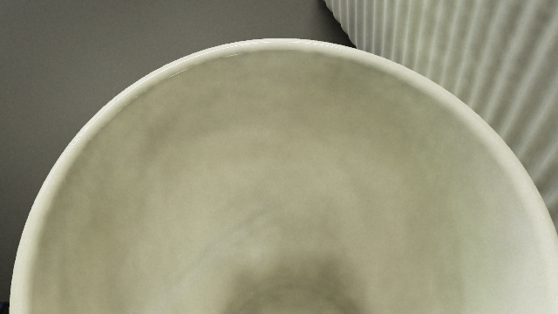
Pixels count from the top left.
Input: For the spot at x=459, y=18, give the up-or-down offset from the gripper's boresight in the wrist image. Give it in metres. Number only. Positive means down.
Output: -0.043
Input: Measure how far the spot at x=26, y=204 is from the gripper's fingertips. Give it in metres. Number only.
Output: 0.134
Input: Find: distance between gripper tips and the spot at x=328, y=88. Give it in metres. Number only.
Output: 0.040
